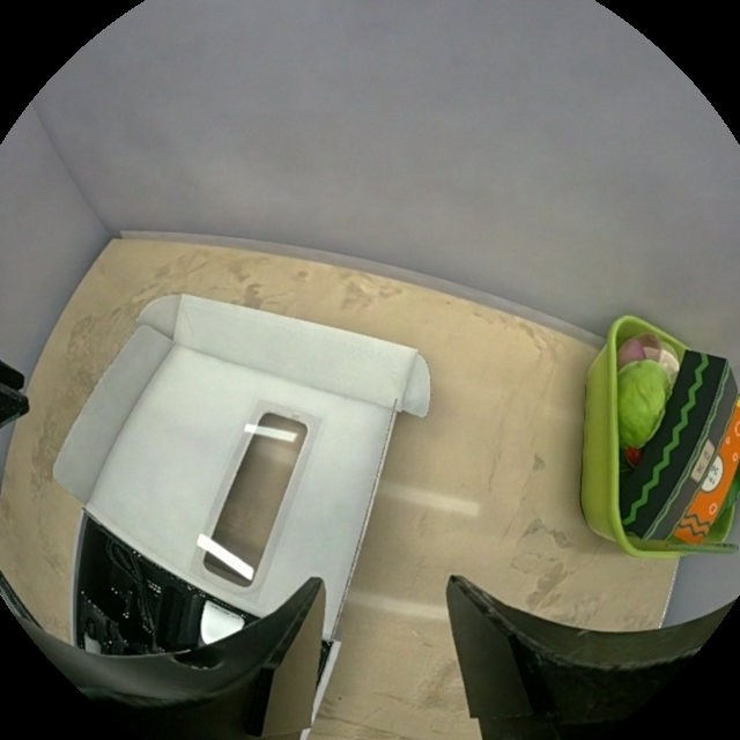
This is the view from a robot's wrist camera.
Q: Approach-axis distance from fingertips to the white box at (258, 479), please. (in centimetres) Number only.
A: 11.8
Q: to get to the light green vegetable, which way does the gripper go and how far on each axis
(in centimetres)
A: 24.9 to the right, 1.5 up, 11.0 forward
Q: How far forward must the end effector still travel before its fingertips draw level with the surface at (199, 503) in centimetres? Number only.
A: 9.1
Q: Tell me the along-axis distance from the gripper's tips to the surface at (607, 186). (in centimetres) Number only.
A: 14.8
Q: In this wrist-cam shot, is the white box at (258, 479) right of the fingers? True or false?
A: False
Q: What planar nudge makes the fingers point straight at the surface at (502, 359) in centimetres?
A: 14.7 to the right, 0.9 up
